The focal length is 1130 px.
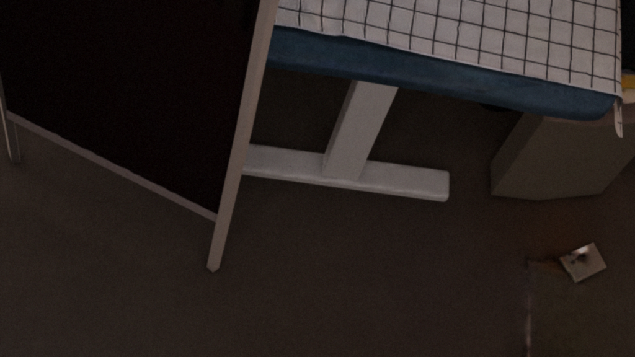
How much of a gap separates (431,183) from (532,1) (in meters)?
0.700

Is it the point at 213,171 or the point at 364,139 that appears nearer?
the point at 213,171

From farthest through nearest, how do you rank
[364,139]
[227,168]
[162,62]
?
[364,139] > [227,168] > [162,62]

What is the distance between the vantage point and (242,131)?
5.986 feet

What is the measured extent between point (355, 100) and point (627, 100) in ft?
1.796

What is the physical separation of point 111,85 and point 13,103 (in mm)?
332

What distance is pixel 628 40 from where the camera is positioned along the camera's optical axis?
221.9cm

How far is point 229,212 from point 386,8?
515 mm

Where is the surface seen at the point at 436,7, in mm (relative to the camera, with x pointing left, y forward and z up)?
(-196, 1851, 280)

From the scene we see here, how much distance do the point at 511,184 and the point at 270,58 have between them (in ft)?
3.024

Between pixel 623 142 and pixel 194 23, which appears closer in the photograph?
pixel 194 23

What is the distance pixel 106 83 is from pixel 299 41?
1.198 ft

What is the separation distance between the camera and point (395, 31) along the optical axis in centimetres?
181.8

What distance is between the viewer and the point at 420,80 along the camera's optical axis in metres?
1.785

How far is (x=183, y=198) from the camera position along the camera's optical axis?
215.5 centimetres

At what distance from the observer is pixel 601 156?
94.75 inches

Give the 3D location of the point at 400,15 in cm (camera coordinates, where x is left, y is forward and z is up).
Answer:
(-13.4, 183.3, 26.5)

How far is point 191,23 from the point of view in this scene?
1658mm

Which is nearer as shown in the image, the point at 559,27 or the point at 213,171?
the point at 559,27

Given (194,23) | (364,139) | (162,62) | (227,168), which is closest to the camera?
(194,23)

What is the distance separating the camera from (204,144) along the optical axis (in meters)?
1.943

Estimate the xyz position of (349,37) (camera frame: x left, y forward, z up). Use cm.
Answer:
(-5.1, 180.1, 22.5)

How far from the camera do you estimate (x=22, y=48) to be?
1.955 m
